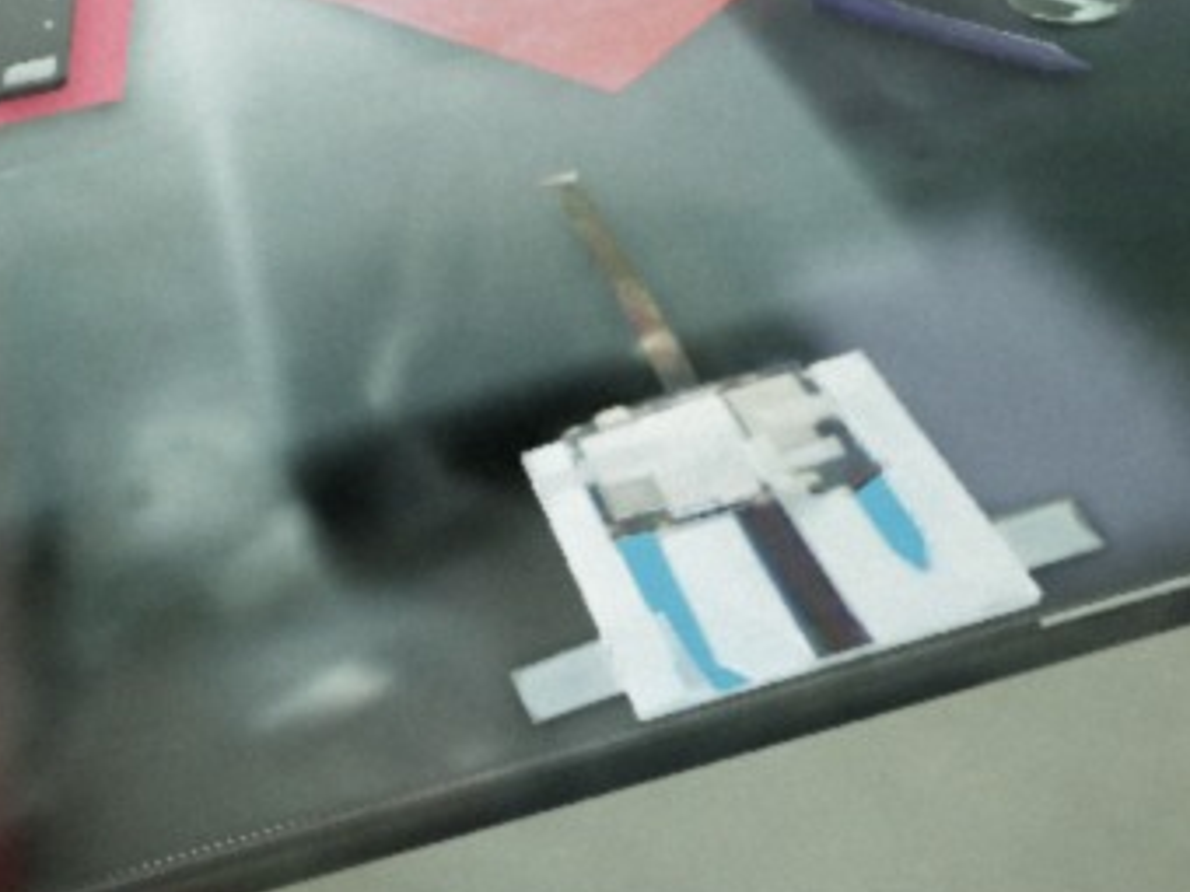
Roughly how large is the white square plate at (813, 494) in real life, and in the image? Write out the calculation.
Actual span ~ 12.9 cm
Opposite edges: (578, 579), (950, 468)
Apparent span = sqrt((950 - 578)**2 + (579 - 468)**2) = 388 px
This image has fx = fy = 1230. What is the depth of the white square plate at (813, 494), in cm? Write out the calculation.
Distance = focal length * actual span / apparent span = 1230 * 12.9 / 388 = 40.9 cm
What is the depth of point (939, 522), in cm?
39.2
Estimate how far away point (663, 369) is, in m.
0.458
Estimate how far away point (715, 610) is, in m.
0.385
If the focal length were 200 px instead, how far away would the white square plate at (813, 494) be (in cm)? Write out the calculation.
Distance = focal length * actual span / apparent span = 200 * 12.9 / 388 = 6.6 cm
